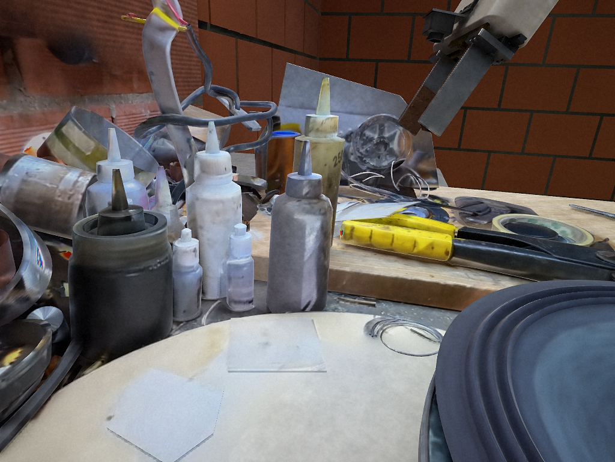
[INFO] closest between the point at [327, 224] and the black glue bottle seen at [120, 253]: the black glue bottle seen at [120, 253]
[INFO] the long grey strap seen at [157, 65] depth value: 314 mm
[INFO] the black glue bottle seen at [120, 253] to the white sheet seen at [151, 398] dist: 88 mm
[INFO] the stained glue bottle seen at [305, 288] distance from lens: 302 mm
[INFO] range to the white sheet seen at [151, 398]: 216 mm
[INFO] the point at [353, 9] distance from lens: 1891 mm
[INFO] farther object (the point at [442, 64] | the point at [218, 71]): the point at [218, 71]
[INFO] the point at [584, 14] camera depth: 1714 mm
